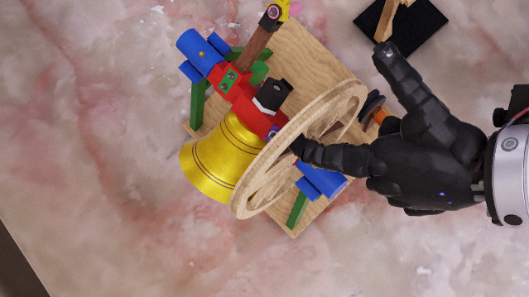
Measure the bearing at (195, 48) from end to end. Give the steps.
Physical size ≈ 4.6 cm
Endpoints: (181, 34), (213, 66)
Apparent size = √((213 - 181)² + (66 - 34)²) = 45 px
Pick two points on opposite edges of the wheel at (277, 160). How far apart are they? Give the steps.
Physical size ≈ 17.1 cm
Endpoints: (230, 210), (358, 79)
Apparent size = √((358 - 230)² + (210 - 79)²) = 183 px
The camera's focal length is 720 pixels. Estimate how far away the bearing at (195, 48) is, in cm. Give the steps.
Depth = focal length · physical size / apparent size = 720 · 4.6 / 45 = 73.6 cm
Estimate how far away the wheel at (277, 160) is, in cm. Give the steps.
Depth = focal length · physical size / apparent size = 720 · 17.1 / 183 = 67.3 cm
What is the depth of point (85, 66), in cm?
89.1
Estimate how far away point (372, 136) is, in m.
0.816
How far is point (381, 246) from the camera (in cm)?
81.3
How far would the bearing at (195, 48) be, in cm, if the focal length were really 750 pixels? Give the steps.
Depth = focal length · physical size / apparent size = 750 · 4.6 / 45 = 76.7 cm
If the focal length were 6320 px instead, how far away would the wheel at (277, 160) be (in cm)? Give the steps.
Depth = focal length · physical size / apparent size = 6320 · 17.1 / 183 = 590.6 cm
